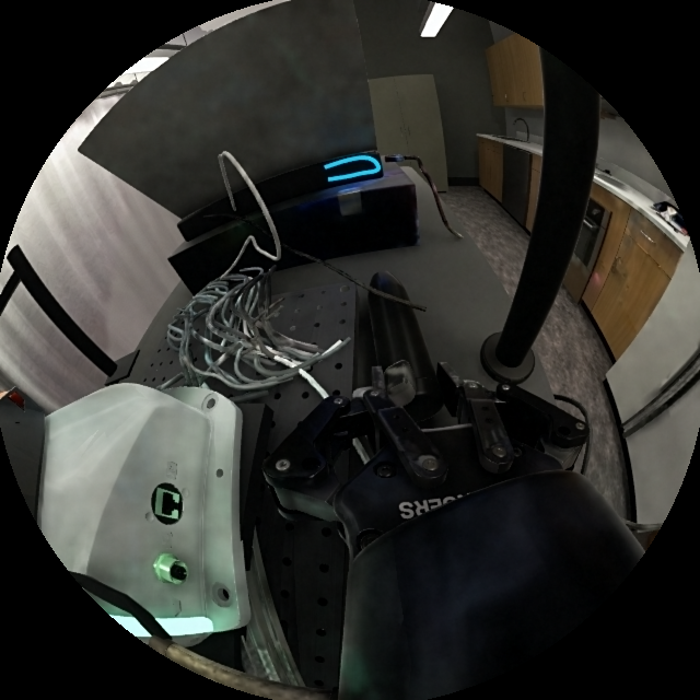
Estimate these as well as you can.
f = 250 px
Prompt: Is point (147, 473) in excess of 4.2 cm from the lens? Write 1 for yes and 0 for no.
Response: 1

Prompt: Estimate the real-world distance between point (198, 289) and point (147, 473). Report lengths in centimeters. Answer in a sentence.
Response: I'd say 38.0 cm.

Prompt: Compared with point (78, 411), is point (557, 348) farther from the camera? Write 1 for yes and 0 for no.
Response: 1

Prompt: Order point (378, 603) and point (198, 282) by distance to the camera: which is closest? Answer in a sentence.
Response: It looks like point (378, 603) is nearer.

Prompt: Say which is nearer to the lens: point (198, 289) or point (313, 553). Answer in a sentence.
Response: It looks like point (313, 553) is nearer.

